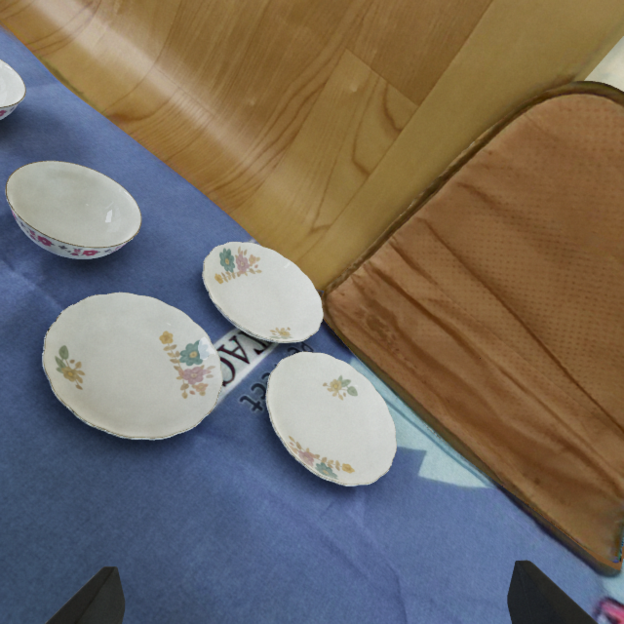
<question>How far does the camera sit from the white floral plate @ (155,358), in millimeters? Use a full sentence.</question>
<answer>The estimated depth of the white floral plate @ (155,358) from the camera is 364 mm.</answer>
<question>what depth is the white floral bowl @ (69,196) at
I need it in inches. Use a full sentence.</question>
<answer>In camera coordinates, the white floral bowl @ (69,196) has a depth of 16.0 in.</answer>
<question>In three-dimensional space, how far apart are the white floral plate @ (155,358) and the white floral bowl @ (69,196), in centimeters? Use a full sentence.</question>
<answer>The distance from the white floral plate @ (155,358) to the white floral bowl @ (69,196) is 15.3 cm.</answer>
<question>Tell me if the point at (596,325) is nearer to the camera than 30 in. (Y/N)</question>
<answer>Y</answer>
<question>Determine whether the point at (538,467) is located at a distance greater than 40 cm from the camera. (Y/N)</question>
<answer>Y</answer>
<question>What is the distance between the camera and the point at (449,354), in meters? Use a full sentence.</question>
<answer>Measured from the camera, the point at (449,354) is 0.529 m away.</answer>
